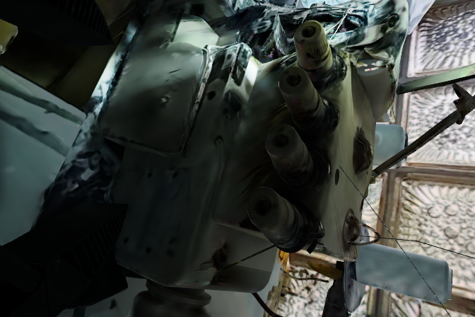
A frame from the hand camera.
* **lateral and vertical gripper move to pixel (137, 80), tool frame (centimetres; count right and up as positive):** -0.9, 3.3
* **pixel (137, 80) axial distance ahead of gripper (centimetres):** 5.1
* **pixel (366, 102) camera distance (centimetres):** 21.3
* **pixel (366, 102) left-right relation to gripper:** right
